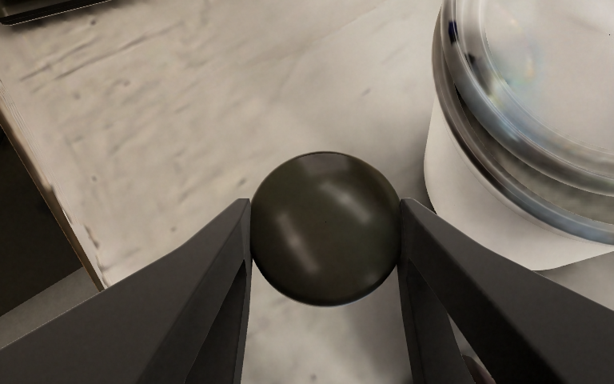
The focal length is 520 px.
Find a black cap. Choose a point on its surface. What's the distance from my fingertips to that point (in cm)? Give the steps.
Where the fingertips would meet: at (324, 220), depth ≈ 12.1 cm
Black cap: at (305, 222), depth ≈ 11.6 cm
Ahead = object depth - fingertip depth = 11.6 - 12.1 = -0.5 cm
Right of the fingertips ≈ -0.5 cm
Down from the fingertips ≈ 0.0 cm
Total distance = √(ahead² + right² + down²) = √((-0.5)² + (-0.5)² + 0.0²) = 0.7 cm
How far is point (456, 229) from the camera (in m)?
0.093
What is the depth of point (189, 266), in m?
0.075
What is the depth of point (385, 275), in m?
0.113
